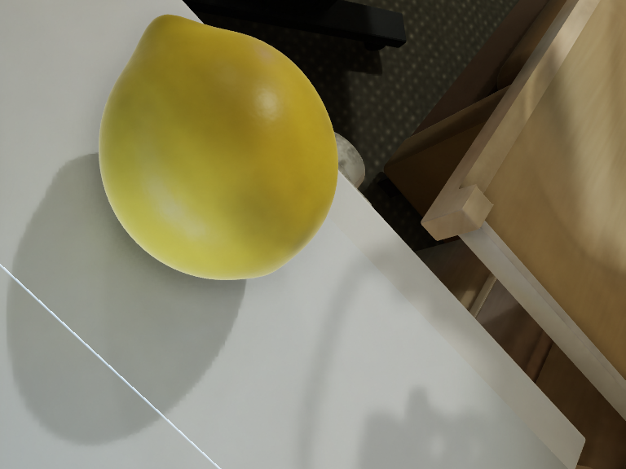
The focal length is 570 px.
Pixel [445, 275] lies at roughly 93.9 cm from the camera.
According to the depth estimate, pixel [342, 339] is 21.3 cm from the camera.
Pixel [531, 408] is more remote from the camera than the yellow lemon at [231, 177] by 12.2 cm.
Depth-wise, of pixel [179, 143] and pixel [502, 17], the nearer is pixel [179, 143].
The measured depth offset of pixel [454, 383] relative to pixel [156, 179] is 10.0 cm.
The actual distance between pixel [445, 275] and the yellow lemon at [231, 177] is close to 84.3 cm.
